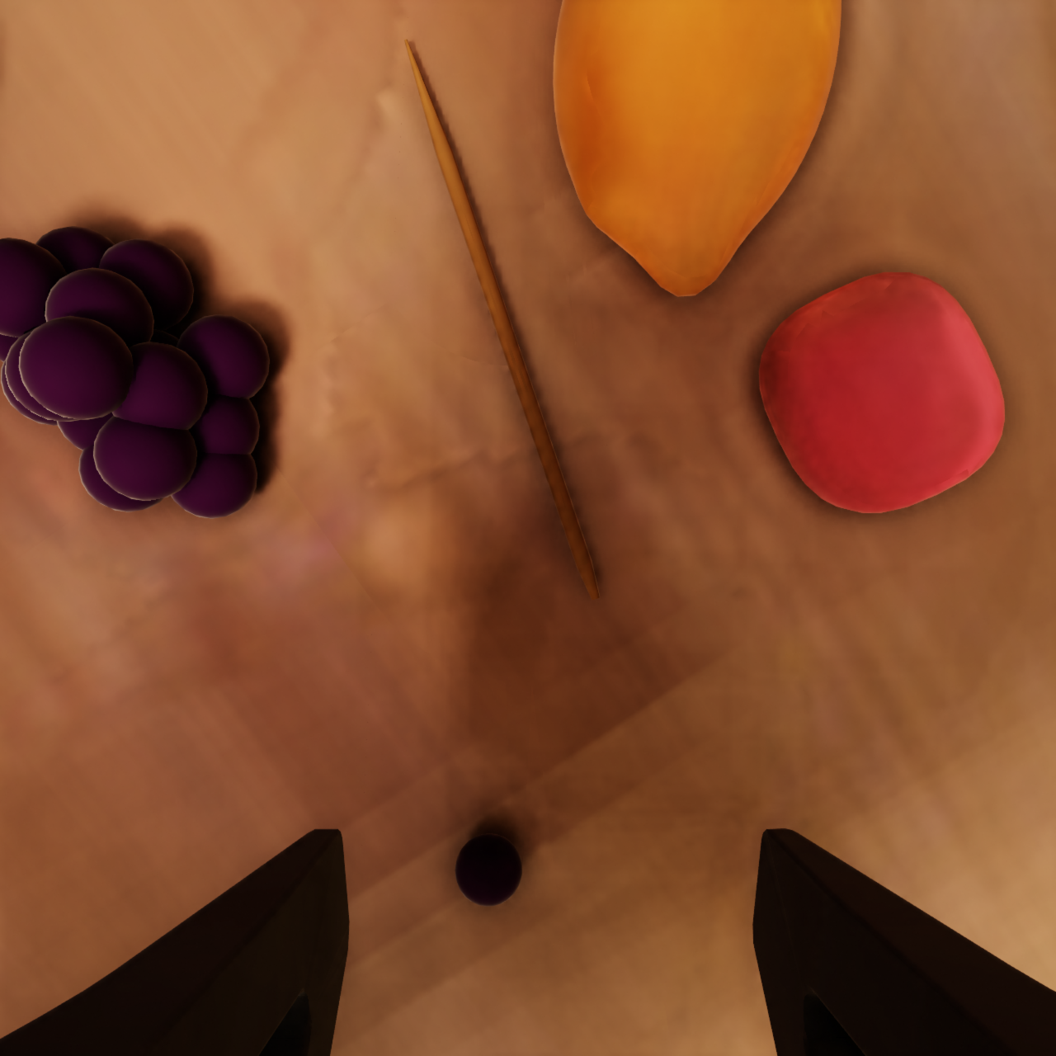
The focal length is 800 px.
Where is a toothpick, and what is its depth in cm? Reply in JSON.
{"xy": [459, 197], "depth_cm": 9.9}
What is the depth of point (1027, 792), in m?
0.114
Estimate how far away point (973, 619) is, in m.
0.110
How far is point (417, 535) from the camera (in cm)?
10.7
